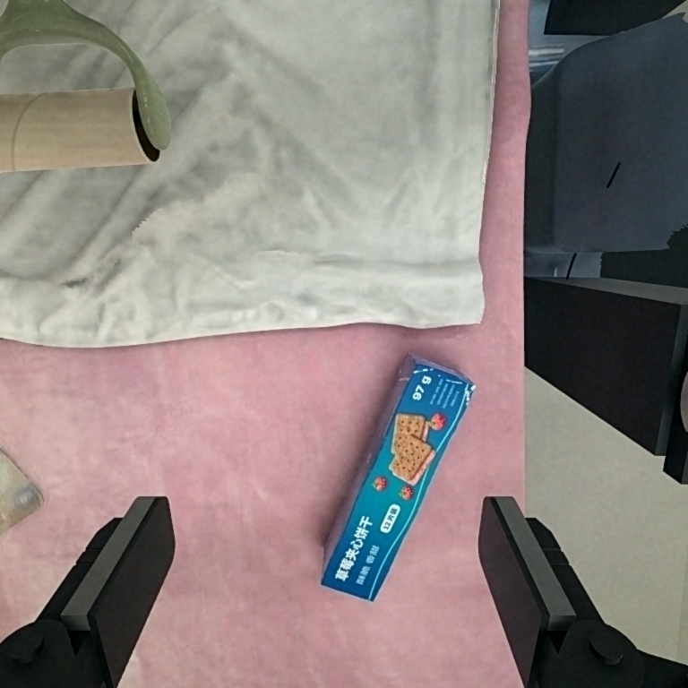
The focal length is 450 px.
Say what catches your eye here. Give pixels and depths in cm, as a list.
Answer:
- blue box (388, 467): 37.0 cm

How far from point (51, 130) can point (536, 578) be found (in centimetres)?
32.7

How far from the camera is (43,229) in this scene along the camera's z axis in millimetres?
374

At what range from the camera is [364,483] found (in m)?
0.37

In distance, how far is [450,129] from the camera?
34.9 centimetres

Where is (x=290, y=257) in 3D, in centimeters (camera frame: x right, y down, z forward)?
(-4.4, -7.2, 37.4)

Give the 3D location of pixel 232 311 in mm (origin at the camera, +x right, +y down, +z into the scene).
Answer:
(-95, -28, 384)

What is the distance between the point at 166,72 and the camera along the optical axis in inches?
13.69

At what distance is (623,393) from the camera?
0.47 m

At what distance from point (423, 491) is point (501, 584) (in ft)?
0.90

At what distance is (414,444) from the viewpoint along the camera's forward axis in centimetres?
36.5

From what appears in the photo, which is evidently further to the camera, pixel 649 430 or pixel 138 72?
pixel 649 430

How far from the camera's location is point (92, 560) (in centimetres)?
10.4

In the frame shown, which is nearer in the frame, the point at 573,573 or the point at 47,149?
the point at 573,573

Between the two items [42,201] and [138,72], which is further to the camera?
[42,201]

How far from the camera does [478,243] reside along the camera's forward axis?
368 millimetres

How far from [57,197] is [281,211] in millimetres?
182

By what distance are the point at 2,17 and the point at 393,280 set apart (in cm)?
29.3
